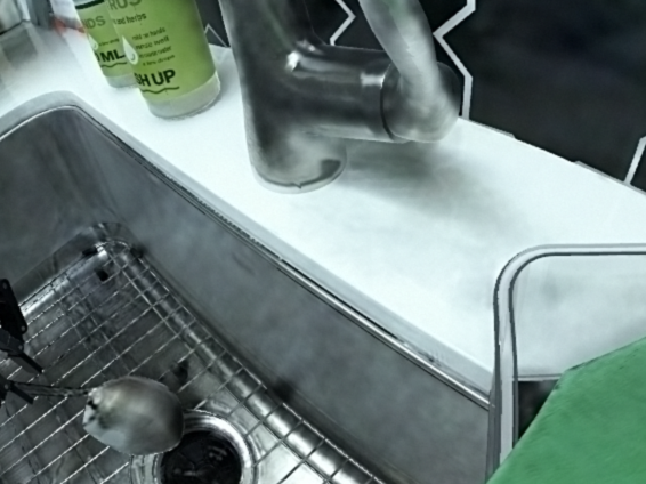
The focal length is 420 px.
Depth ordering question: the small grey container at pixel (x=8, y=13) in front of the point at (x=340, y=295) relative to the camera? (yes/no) no
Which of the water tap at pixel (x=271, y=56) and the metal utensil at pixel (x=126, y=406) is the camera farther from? the metal utensil
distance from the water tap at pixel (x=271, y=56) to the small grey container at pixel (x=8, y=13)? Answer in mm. 1017 mm
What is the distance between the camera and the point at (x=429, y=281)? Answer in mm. 176 mm
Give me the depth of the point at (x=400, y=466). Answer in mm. 288 mm
